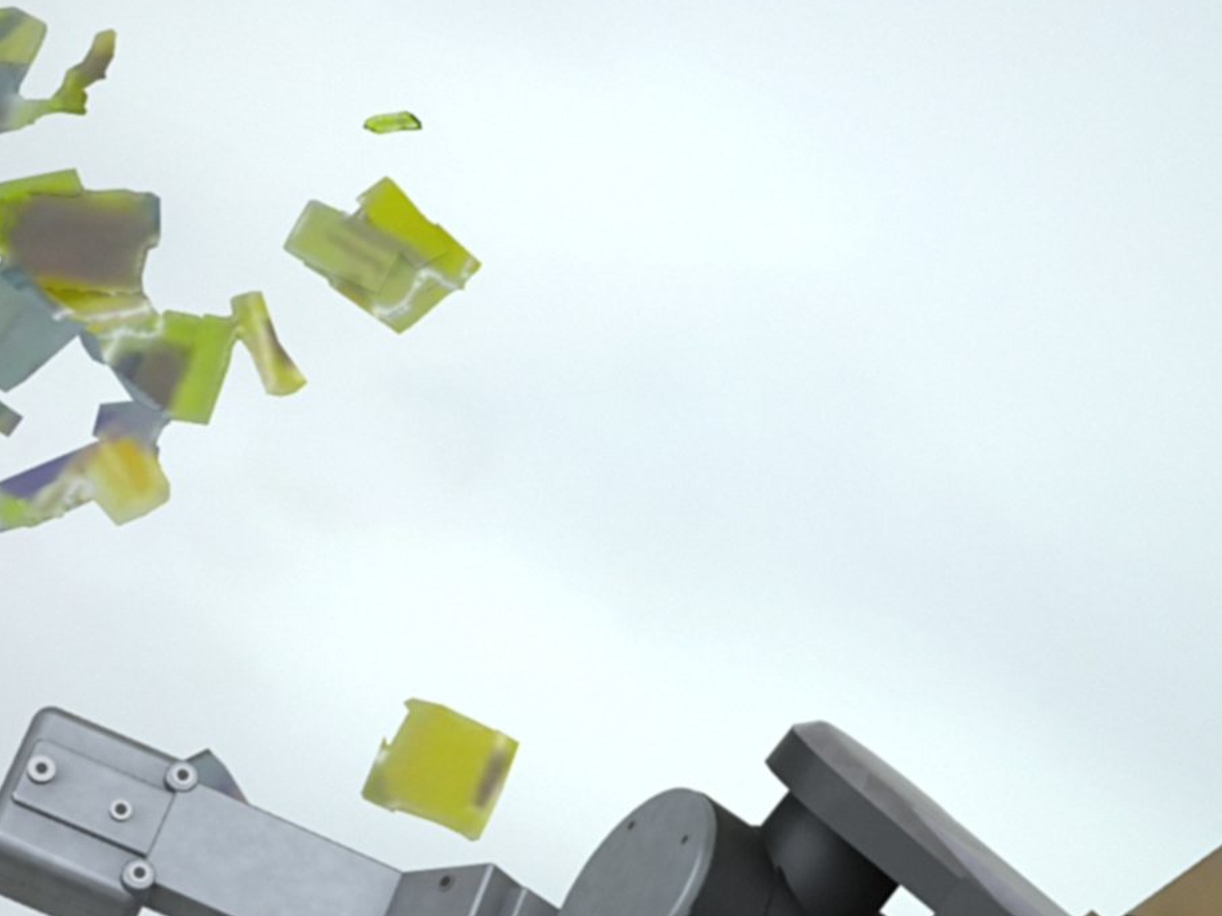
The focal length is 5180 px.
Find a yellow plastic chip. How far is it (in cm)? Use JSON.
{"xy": [458, 766], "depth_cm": 151.1}
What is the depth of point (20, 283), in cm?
159.5
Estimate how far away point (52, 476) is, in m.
1.560
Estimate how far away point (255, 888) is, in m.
1.254
